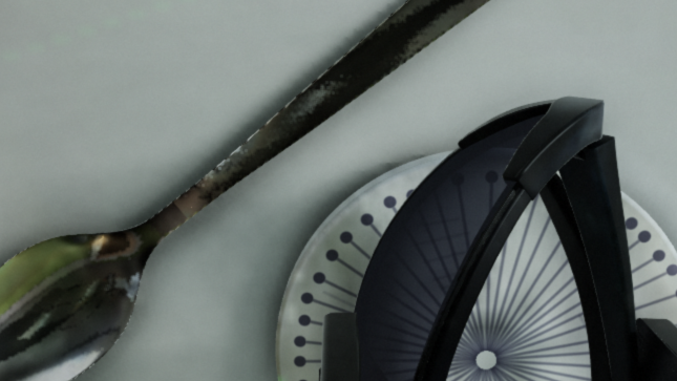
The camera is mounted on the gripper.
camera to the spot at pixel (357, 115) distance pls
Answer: 0.184 m.
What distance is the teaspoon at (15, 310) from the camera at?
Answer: 0.190 m.
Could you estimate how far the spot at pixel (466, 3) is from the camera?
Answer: 0.174 m.
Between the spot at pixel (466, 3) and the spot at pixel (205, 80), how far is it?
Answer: 0.063 m.
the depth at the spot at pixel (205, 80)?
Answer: 0.183 m.
